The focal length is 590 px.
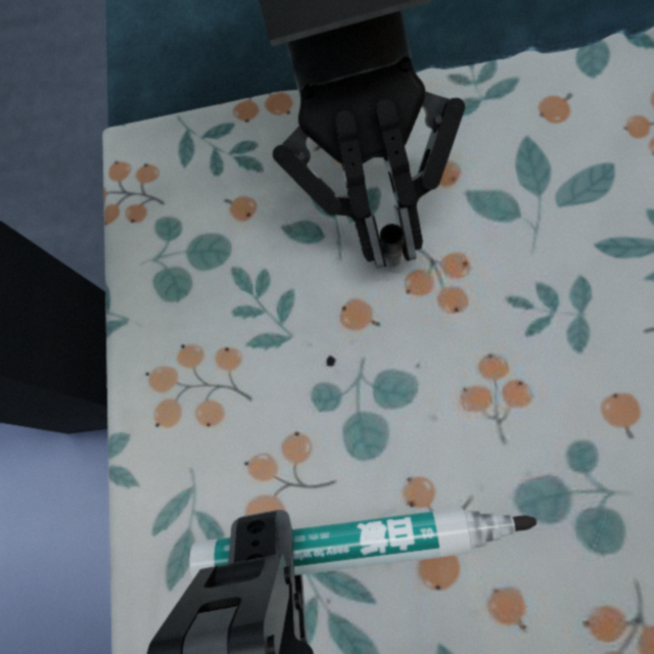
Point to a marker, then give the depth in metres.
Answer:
(410,536), 0.213 metres

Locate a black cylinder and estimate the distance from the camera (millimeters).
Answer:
(395, 233), 414 millimeters

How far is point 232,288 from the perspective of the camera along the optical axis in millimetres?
466

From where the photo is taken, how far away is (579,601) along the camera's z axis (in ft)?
1.253

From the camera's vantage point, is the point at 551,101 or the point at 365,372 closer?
the point at 365,372

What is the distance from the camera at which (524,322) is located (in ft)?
1.422

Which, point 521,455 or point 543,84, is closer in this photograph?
point 521,455

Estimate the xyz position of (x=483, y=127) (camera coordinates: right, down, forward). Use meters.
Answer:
(0.127, -0.161, 0.479)

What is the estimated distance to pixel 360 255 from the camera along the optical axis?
1.514ft

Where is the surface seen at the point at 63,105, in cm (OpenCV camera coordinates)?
(-63.5, -53.4, 143.1)

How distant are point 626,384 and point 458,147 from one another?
8.69 inches

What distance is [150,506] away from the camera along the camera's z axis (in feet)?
1.406

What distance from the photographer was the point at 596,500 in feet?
1.302

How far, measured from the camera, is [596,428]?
40.9 cm

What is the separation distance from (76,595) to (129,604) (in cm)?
46.1

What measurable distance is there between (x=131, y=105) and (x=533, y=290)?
377mm

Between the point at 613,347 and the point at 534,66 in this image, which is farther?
the point at 534,66

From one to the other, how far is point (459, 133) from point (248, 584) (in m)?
0.417

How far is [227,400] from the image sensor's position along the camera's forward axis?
44.3cm
